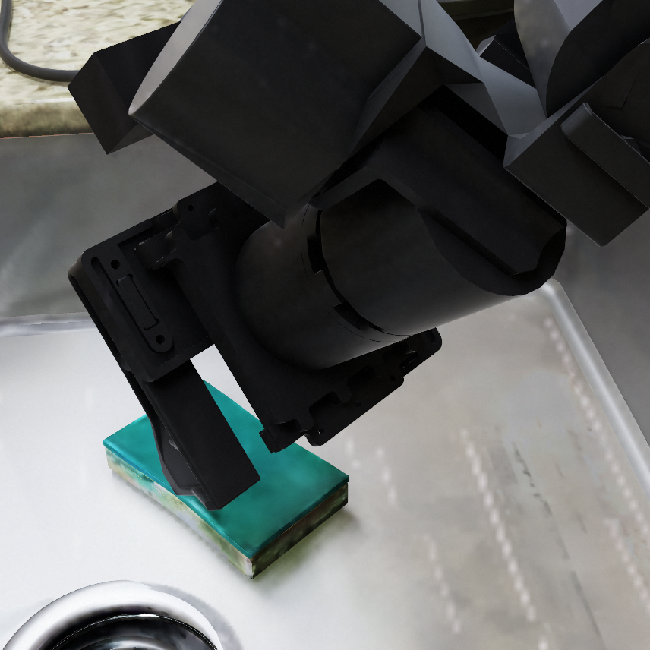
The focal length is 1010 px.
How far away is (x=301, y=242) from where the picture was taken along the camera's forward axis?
31.4cm

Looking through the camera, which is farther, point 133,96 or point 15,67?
point 15,67

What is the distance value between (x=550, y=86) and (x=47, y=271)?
0.435 m

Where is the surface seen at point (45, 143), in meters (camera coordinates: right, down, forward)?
(-0.157, -0.102, 0.567)

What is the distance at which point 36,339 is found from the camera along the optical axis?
0.621 metres

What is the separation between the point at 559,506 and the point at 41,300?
333 millimetres

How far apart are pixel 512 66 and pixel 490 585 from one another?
0.262 m

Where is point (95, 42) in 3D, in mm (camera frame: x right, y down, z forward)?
(-139, -170, 609)

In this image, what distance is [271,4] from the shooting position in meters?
0.246

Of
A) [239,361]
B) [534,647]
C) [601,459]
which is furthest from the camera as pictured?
[601,459]

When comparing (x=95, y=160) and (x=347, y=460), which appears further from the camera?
(x=95, y=160)

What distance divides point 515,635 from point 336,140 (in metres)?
0.279

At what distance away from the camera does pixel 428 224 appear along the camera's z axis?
0.267 meters

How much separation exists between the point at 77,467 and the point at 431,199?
335mm

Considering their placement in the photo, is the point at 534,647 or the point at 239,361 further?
the point at 534,647

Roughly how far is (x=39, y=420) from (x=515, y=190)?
14.65 inches

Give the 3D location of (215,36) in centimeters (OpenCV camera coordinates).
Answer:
(-2.6, -6.9, 24.3)

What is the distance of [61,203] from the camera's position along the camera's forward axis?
1.935 ft

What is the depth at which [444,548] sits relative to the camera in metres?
0.490

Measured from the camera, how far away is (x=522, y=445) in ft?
1.786

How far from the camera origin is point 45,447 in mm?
549

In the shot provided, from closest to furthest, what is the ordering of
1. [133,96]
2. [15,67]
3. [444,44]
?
[444,44]
[133,96]
[15,67]

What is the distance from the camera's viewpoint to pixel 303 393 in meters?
0.356
